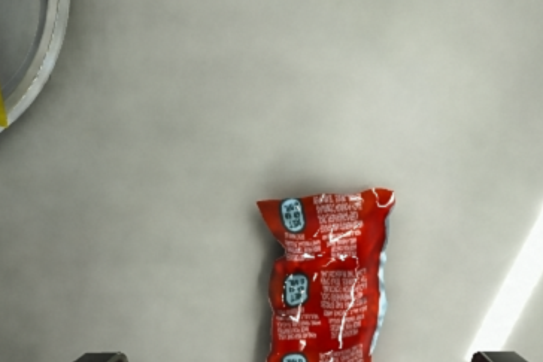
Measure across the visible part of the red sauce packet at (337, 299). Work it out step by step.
Real size ≈ 3.5 cm
Edge pixels: (270, 302), (386, 298)
Size in pixels = √((386 − 270)² + (302 − 298)²) = 116 px
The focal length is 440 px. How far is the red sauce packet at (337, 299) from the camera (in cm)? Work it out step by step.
Distance = focal length × real size ÷ size in pixels = 440 × 3.5 ÷ 116 = 13.3 cm
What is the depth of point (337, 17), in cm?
12.1
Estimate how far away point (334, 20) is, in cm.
12.1
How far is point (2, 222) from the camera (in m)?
0.128
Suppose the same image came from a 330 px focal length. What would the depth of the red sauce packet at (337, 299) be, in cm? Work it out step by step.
Distance = focal length × real size ÷ size in pixels = 330 × 3.5 ÷ 116 = 10.0 cm
